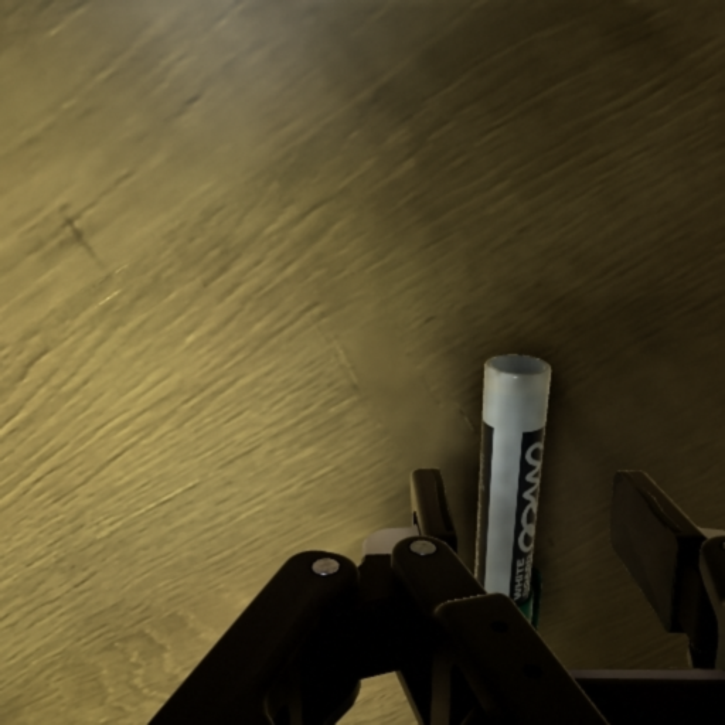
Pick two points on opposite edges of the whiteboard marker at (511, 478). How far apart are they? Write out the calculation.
Real size ≈ 1.7 cm
Edges: (480, 477), (539, 480)
Size in the image = sqrt((539 - 480)^2 + (480 - 477)^2) = 59 px
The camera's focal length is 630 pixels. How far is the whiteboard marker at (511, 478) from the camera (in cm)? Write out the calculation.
Distance = focal length * real size / size in the image = 630 * 1.7 / 59 = 18.2 cm
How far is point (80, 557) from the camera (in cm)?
21.4
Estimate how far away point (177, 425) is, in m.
0.20
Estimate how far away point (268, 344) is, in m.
0.19
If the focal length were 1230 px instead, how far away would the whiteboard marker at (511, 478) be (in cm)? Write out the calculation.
Distance = focal length * real size / size in the image = 1230 * 1.7 / 59 = 35.4 cm
